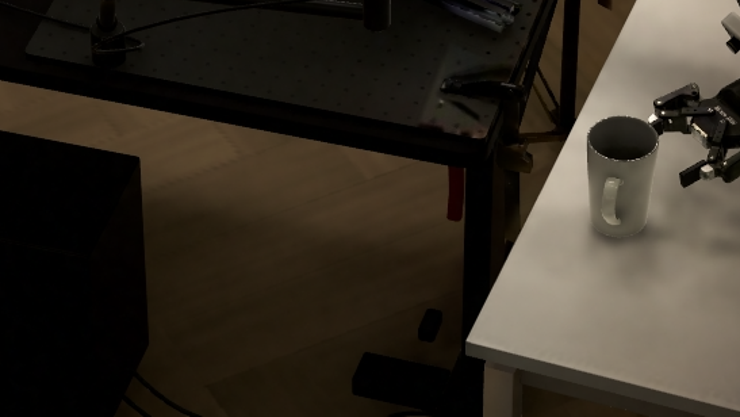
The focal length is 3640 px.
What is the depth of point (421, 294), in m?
5.359
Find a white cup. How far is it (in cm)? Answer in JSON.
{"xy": [620, 215], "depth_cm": 431.5}
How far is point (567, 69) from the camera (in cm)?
547.6
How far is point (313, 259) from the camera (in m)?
5.425
